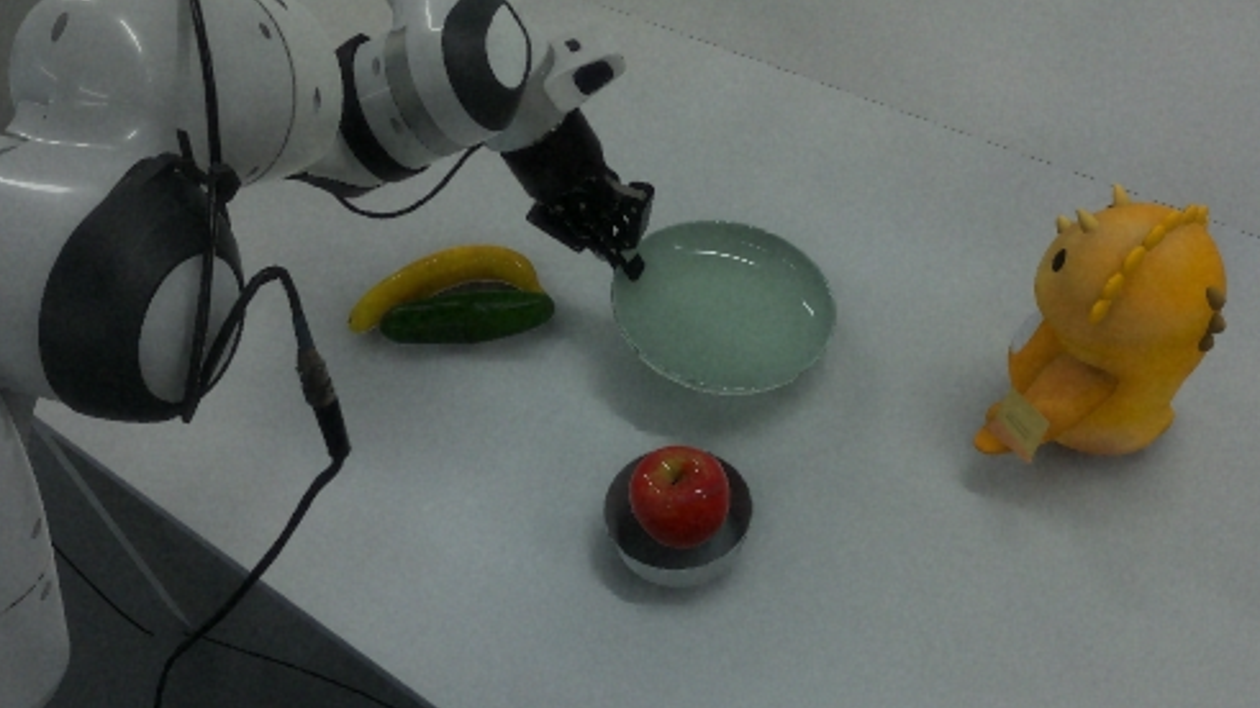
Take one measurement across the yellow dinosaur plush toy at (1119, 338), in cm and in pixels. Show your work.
True span: about 12.3 cm
Edge pixels: (1036, 308), (1195, 366)
Span in pixels = sqrt((1195 - 1036)^2 + (366 - 308)^2) = 169 px
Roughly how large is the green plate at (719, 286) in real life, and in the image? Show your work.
True span: about 19.6 cm
Edge pixels: (613, 307), (835, 307)
Span in pixels = 835 - 613 = 222 px
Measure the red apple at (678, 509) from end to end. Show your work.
True span: about 8.1 cm
Edge pixels: (678, 446), (678, 548)
Span in pixels = 548 - 446 = 102 px
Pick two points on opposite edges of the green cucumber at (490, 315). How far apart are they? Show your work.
True span: about 16.4 cm
Edge pixels: (380, 322), (553, 312)
Span in pixels = sqrt((553 - 380)^2 + (322 - 312)^2) = 173 px
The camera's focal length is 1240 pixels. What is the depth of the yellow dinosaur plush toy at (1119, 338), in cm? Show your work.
Depth = focal length * true span / span in pixels = 1240 * 12.3 / 169 = 90.2 cm
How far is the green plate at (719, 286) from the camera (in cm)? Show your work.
Depth = focal length * true span / span in pixels = 1240 * 19.6 / 222 = 109.5 cm
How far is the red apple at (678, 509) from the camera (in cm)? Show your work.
Depth = focal length * true span / span in pixels = 1240 * 8.1 / 102 = 98.5 cm
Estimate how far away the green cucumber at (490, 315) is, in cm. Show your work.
Depth = focal length * true span / span in pixels = 1240 * 16.4 / 173 = 117.5 cm
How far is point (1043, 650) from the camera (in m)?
0.93
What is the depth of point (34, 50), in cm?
56.0
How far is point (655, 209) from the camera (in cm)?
126.1
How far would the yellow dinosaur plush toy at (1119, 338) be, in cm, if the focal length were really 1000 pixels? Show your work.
Depth = focal length * true span / span in pixels = 1000 * 12.3 / 169 = 72.8 cm
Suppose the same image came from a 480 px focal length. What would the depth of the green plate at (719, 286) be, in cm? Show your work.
Depth = focal length * true span / span in pixels = 480 * 19.6 / 222 = 42.4 cm
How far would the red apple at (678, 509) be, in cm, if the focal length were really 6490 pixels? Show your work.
Depth = focal length * true span / span in pixels = 6490 * 8.1 / 102 = 515.4 cm
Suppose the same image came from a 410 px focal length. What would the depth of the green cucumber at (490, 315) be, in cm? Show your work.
Depth = focal length * true span / span in pixels = 410 * 16.4 / 173 = 38.9 cm
